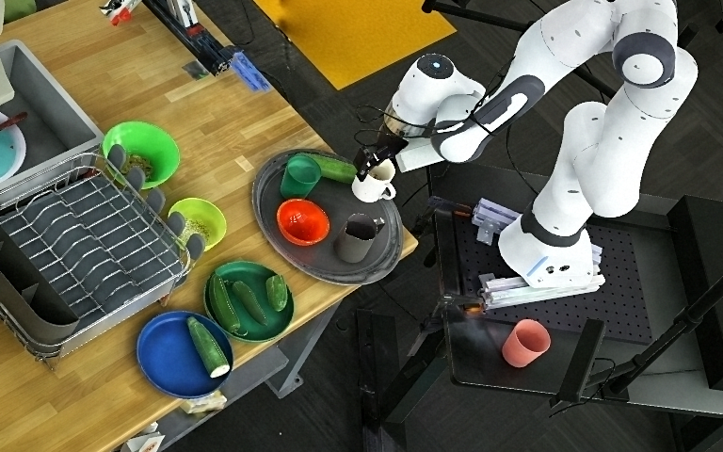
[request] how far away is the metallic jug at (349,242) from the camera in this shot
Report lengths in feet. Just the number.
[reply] 8.5
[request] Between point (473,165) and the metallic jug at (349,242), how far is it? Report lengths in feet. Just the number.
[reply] 1.6
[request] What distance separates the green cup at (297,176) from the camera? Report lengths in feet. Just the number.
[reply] 8.9
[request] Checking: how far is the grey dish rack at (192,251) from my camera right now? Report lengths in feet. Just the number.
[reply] 7.9
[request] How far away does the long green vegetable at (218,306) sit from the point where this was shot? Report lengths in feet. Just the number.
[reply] 8.0
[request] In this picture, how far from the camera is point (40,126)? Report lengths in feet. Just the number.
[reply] 8.4
